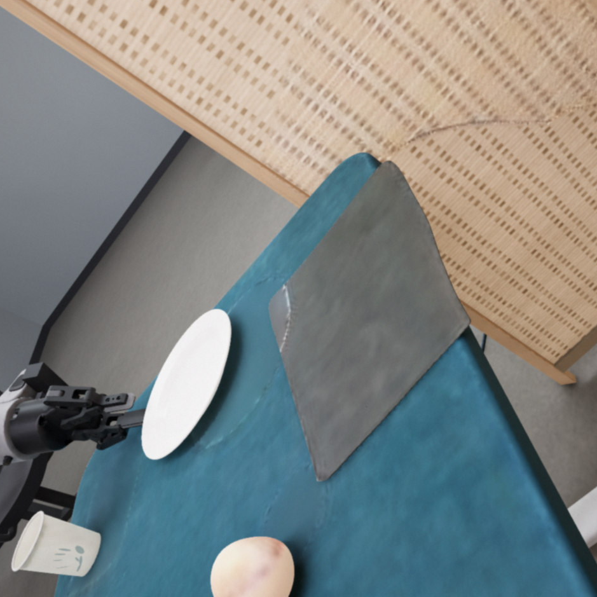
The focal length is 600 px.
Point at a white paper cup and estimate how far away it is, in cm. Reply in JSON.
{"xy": [44, 536], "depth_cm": 73.7}
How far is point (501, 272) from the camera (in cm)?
103.9
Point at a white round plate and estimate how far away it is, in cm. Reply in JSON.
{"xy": [192, 372], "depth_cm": 80.8}
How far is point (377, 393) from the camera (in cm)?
49.4
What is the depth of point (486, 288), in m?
1.052
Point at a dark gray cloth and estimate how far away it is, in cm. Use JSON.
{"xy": [390, 287], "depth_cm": 55.3}
